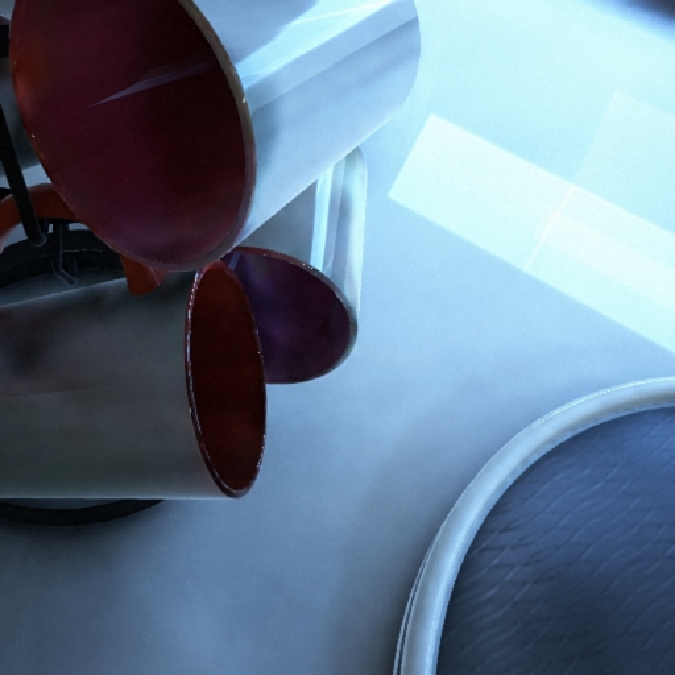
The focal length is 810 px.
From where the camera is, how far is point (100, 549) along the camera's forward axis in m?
0.415

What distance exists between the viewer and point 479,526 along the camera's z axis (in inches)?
16.75

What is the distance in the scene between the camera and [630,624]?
1.319ft

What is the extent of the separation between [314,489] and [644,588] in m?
0.180

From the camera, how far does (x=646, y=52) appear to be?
84.6cm

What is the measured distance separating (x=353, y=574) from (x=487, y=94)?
495 mm

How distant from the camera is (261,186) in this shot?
8.22 inches

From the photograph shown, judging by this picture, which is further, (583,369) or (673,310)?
(673,310)

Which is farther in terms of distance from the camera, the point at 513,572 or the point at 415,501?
the point at 415,501

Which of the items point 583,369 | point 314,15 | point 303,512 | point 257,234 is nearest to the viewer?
point 314,15

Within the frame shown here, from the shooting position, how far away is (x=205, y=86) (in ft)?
0.961

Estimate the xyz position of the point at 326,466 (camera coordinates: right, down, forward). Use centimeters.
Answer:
(-0.6, 7.4, 46.5)

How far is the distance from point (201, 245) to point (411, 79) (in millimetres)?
100

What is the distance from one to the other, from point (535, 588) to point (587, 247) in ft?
1.011

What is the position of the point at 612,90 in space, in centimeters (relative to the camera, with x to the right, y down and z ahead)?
(26.7, -24.0, 78.6)

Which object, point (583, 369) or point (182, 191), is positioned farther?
point (583, 369)

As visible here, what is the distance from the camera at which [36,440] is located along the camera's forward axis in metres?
0.277

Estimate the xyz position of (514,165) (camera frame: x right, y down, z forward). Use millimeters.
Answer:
(149, -145, 682)

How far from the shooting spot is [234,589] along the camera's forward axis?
41.0cm

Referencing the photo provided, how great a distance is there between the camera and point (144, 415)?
10.41 inches

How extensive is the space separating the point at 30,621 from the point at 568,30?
0.762m

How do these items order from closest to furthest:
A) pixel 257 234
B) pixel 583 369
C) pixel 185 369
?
pixel 185 369 → pixel 257 234 → pixel 583 369

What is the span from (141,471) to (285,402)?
0.218 metres
